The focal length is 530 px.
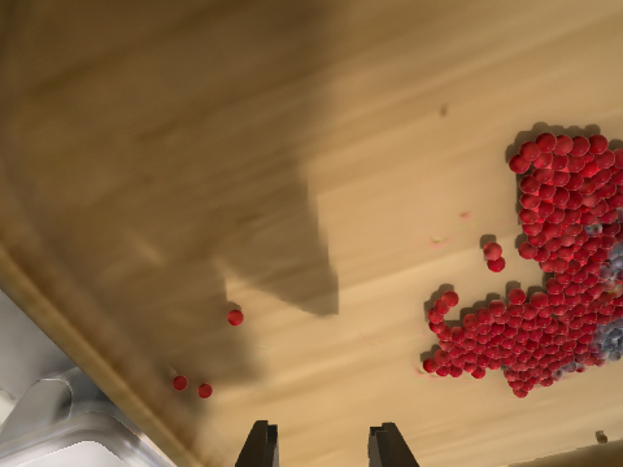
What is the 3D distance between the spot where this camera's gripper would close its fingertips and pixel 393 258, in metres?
0.045

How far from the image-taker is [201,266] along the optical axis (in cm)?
12.7

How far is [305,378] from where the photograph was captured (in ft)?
0.495

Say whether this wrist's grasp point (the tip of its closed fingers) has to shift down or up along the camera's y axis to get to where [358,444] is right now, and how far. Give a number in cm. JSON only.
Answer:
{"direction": "down", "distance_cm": 2.0}

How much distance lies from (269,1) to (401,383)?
0.108 metres

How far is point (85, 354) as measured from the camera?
127 millimetres

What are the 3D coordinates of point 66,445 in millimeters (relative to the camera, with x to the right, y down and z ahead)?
(-71, 61, 152)

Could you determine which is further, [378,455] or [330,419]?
[330,419]

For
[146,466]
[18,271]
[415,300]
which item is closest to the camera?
[18,271]

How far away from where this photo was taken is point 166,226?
0.394 feet

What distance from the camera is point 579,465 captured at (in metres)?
0.174

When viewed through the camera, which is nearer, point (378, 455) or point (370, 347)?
point (378, 455)

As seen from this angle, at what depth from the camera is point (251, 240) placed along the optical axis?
123 millimetres

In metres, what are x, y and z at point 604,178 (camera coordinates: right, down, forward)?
(0.061, -0.011, 0.111)

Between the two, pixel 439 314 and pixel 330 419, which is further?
pixel 330 419

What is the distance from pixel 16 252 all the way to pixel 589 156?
12.2 centimetres

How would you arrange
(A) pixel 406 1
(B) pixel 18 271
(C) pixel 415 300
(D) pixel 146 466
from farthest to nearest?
1. (D) pixel 146 466
2. (C) pixel 415 300
3. (B) pixel 18 271
4. (A) pixel 406 1

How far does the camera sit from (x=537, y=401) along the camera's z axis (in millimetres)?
159

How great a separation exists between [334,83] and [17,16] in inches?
2.28

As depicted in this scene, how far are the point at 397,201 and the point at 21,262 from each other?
0.083 meters

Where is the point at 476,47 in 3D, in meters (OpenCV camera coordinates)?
(0.031, -0.035, 0.099)

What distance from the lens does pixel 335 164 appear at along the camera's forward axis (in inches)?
4.40

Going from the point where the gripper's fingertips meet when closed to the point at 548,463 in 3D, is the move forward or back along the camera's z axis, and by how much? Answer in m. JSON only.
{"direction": "forward", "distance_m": 0.055}

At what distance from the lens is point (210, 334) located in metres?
0.140

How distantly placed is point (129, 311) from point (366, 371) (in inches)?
2.63

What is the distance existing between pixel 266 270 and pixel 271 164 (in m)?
0.029

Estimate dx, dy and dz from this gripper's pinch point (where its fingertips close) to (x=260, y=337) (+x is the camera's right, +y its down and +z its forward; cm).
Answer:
(-1.7, -1.9, 1.9)
